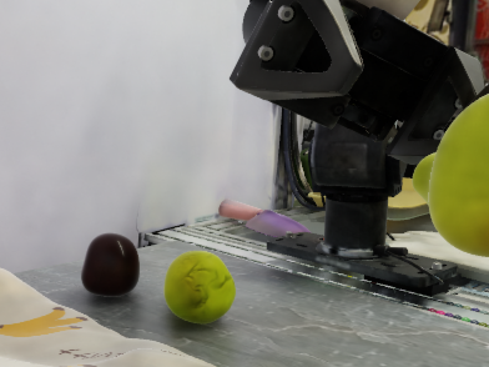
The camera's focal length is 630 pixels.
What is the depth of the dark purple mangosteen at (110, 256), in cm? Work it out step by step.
Real size ≈ 6.2 cm
Endpoints: (110, 232), (110, 296)
Size in pixels = 296 - 232 = 64 px
Distance from the camera = focal length × real size / size in pixels = 630 × 6.2 / 64 = 61.0 cm
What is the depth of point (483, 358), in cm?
46.4
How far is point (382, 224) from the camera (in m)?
0.640
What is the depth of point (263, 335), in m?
0.518
